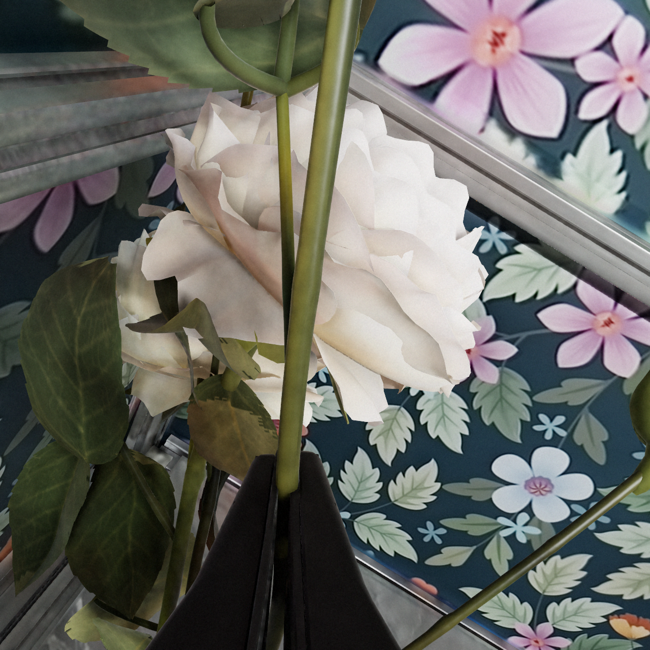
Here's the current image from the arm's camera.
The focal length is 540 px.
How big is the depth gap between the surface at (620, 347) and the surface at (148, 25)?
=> by 0.339 meters
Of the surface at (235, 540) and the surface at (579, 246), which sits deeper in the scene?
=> My answer is the surface at (579, 246).
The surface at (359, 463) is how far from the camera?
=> 0.545 meters.
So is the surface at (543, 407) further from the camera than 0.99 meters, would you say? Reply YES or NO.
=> NO.
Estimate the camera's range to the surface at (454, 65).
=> Somewhere near 0.361 meters.
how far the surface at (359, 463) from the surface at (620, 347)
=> About 0.262 meters, straight-line.
